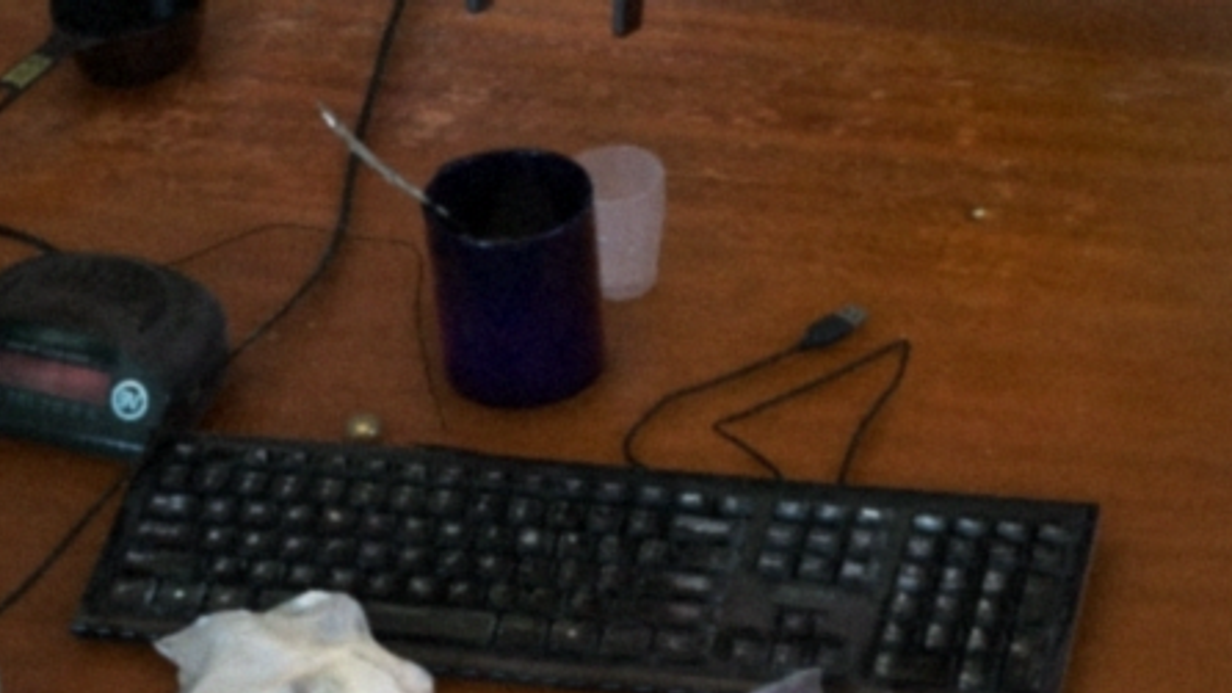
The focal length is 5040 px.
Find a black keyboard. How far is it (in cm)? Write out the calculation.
Location: (730, 581)
Edge pixels: (105, 539), (1079, 618)
Apparent size = √((1079 − 105)² + (618 − 539)²) = 977 px
Real size ≈ 45.2 cm
Distance = focal length × real size ÷ apparent size = 5040 × 45.2 ÷ 977 = 233.2 cm
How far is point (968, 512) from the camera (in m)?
2.287
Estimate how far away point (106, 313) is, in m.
2.414
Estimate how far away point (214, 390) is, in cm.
242.8
